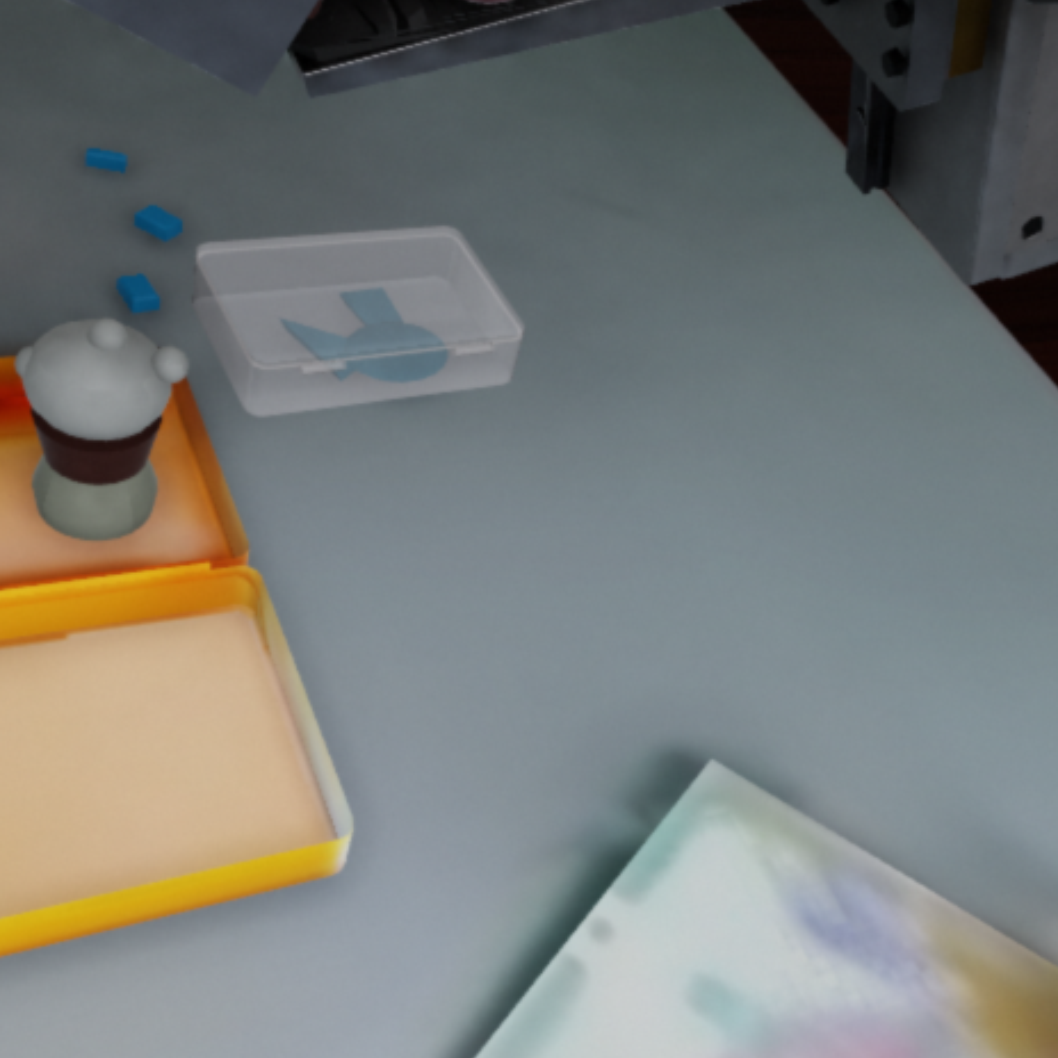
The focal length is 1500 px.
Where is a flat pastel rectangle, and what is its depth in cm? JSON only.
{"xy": [856, 1004], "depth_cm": 38.2}
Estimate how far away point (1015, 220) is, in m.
0.241
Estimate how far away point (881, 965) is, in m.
0.393
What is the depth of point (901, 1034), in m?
0.380
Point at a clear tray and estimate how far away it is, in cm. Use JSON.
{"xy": [283, 320], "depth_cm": 47.6}
